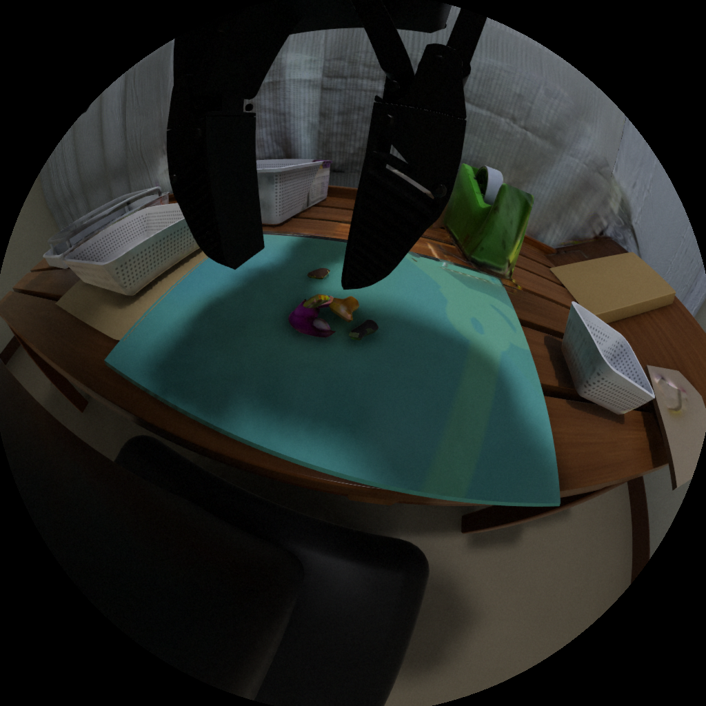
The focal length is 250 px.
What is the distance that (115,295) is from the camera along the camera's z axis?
0.151 metres

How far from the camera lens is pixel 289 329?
139 millimetres

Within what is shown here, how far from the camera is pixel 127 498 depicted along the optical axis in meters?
0.062

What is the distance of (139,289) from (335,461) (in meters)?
0.210

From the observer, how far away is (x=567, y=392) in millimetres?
141

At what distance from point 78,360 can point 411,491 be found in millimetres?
231

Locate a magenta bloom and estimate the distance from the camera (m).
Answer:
(308,317), 0.135 m

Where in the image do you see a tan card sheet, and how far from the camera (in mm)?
[106, 310], 137 mm

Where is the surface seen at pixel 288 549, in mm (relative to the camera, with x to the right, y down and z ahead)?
(-68, 209, 201)

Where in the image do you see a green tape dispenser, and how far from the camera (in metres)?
(478, 238), 0.236 metres

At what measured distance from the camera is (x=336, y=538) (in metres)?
0.225

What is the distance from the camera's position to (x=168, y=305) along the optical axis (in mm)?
144

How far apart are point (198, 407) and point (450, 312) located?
16.8 cm

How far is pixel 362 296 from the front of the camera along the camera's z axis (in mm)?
169

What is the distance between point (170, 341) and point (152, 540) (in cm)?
11.3

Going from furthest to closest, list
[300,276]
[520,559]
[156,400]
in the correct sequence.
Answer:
[520,559], [300,276], [156,400]

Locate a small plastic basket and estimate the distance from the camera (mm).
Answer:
(591, 365), 110 mm

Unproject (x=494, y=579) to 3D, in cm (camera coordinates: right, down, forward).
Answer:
(31.9, 51.0, 32.8)

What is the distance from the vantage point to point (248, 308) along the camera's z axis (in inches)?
5.85

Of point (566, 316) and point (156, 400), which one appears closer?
point (156, 400)

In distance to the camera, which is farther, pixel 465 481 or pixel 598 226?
pixel 598 226
